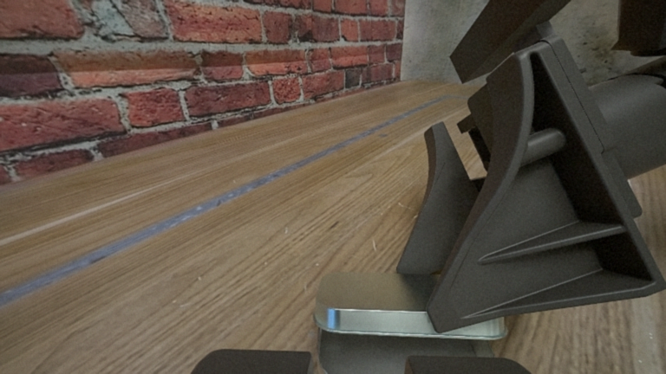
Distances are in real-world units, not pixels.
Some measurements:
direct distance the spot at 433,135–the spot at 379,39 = 82.7 cm
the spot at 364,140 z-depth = 44.5 cm
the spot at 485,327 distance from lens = 11.0 cm
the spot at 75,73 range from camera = 35.6 cm
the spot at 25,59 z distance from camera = 31.9 cm
